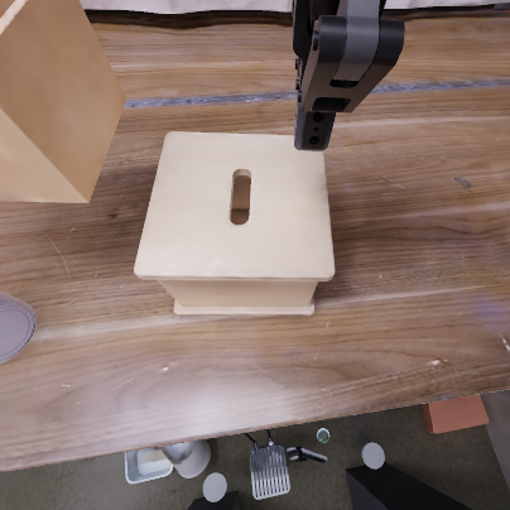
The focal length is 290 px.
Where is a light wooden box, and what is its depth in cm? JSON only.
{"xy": [258, 250], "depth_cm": 22.1}
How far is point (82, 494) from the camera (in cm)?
91.2
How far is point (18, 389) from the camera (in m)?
0.270
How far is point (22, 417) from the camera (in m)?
0.260
